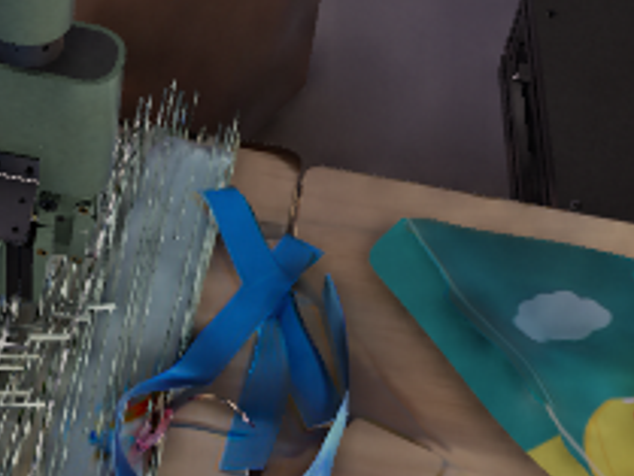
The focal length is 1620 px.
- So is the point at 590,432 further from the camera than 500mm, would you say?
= yes
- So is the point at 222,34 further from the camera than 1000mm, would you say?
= yes
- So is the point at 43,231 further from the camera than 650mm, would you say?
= yes
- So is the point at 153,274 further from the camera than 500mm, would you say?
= yes
